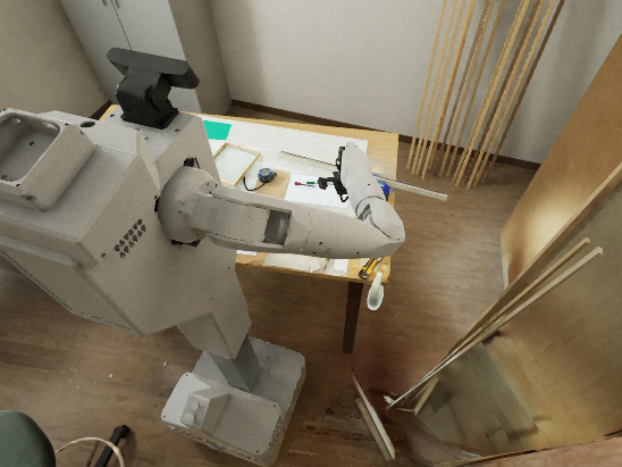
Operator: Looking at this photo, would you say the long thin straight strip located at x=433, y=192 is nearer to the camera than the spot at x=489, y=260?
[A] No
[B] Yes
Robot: B
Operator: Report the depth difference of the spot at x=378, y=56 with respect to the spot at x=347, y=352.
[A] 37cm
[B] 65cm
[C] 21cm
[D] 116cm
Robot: B
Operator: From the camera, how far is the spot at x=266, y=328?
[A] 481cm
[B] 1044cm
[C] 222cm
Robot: C
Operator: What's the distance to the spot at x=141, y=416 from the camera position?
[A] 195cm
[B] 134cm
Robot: A
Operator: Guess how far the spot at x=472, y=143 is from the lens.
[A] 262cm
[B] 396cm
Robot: A
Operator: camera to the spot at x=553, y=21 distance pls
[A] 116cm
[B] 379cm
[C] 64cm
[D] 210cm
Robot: D
